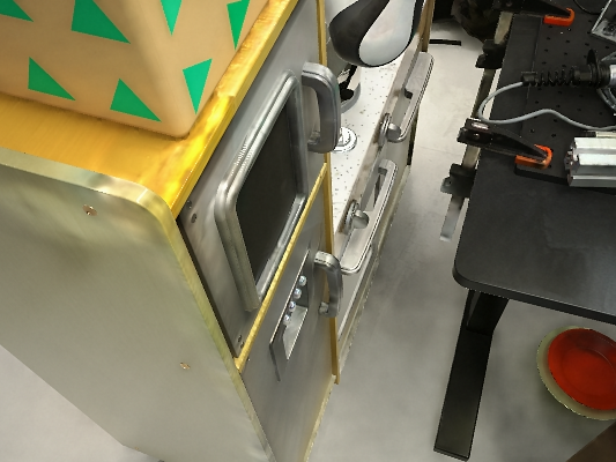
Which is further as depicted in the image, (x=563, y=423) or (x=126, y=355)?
(x=563, y=423)

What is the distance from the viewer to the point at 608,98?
2.492 ft

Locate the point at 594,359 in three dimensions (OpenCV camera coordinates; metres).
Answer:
(0.608, 0.274, 1.299)

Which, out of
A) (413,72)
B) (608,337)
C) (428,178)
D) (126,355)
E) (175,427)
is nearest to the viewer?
(126,355)

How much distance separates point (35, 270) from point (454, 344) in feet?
3.438

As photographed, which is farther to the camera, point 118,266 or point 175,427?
point 175,427

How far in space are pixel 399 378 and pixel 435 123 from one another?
0.762 m

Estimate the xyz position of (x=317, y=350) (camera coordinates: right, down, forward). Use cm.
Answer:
(1.5, 19.8, 100.5)

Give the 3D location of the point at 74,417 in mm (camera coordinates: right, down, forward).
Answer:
(-508, 406, 1307)

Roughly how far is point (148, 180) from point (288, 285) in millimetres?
349

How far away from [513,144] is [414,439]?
75.4 centimetres

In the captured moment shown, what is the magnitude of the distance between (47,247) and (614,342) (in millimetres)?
1230

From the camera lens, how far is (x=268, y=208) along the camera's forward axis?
20.96 inches

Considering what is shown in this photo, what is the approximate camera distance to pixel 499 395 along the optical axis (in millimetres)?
1290

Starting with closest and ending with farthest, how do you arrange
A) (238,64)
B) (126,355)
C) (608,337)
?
1. (238,64)
2. (126,355)
3. (608,337)

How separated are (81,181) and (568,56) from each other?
2.303ft

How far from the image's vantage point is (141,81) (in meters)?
0.337

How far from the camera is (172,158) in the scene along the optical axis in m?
0.370

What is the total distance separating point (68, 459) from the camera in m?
1.259

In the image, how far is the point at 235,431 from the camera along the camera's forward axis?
0.743 meters

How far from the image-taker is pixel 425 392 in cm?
130.1

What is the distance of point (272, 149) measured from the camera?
500 mm

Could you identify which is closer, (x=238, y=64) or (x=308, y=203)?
(x=238, y=64)
